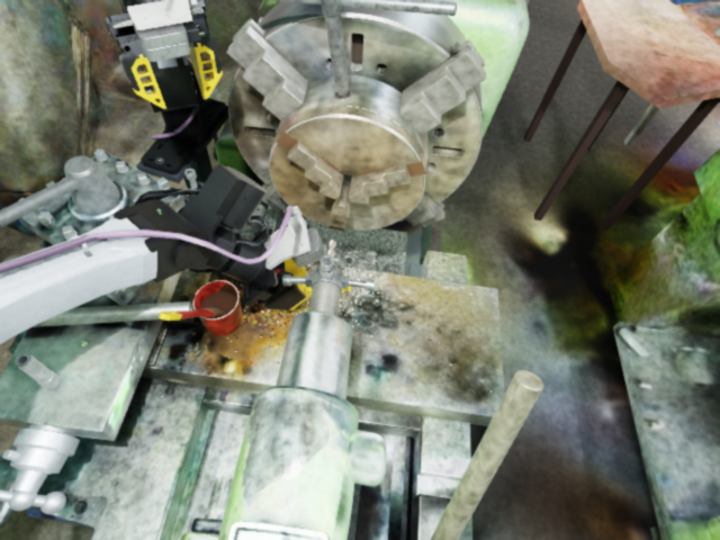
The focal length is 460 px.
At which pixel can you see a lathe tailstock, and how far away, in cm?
(309, 423), 42.7 cm

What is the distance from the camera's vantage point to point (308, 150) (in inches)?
24.72

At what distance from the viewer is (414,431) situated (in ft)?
2.185

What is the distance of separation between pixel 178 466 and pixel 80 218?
0.339 metres

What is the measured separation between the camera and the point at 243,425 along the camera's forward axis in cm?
69.6

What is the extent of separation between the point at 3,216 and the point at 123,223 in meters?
0.104

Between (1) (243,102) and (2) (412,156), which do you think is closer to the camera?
(2) (412,156)

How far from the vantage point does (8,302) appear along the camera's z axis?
1.258 feet

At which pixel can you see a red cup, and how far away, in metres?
(227, 295), 0.662 metres

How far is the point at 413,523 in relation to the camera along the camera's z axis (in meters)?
0.618

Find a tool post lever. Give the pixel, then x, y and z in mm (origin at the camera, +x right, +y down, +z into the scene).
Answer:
(82, 189), at (-316, -92, 526)

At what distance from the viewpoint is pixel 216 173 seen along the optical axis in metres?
0.546

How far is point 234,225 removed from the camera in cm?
57.2

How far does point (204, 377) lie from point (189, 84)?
0.461 meters

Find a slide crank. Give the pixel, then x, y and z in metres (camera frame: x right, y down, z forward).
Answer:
(36,452), at (-0.350, 0.198, 0.499)

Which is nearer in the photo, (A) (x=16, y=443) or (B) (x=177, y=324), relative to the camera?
(A) (x=16, y=443)

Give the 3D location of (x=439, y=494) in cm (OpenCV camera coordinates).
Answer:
(10.8, 30.6, 62.8)

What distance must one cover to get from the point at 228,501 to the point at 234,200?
326mm

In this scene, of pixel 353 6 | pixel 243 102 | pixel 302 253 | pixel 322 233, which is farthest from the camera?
pixel 322 233

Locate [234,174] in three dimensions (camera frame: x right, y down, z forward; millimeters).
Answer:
(-149, -113, 546)

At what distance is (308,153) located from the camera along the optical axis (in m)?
0.625
